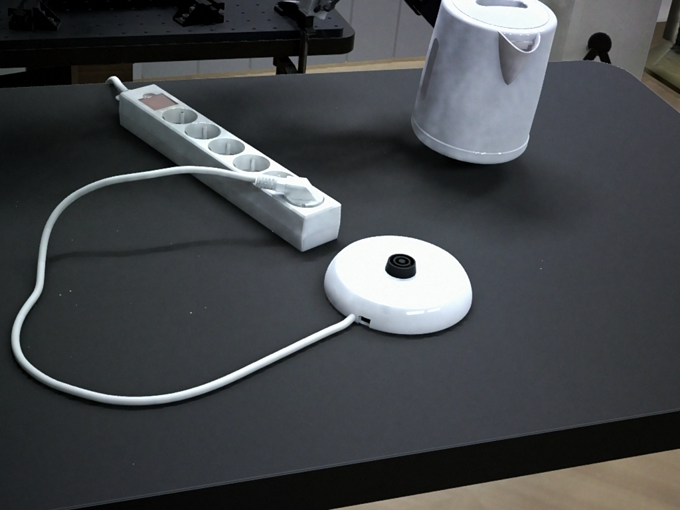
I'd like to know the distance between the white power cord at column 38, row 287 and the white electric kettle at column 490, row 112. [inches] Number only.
19.7
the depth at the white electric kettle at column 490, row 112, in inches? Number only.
47.4
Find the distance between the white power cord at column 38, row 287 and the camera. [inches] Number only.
39.8
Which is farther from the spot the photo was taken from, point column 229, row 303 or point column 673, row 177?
point column 673, row 177
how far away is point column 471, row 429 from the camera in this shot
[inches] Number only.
36.1
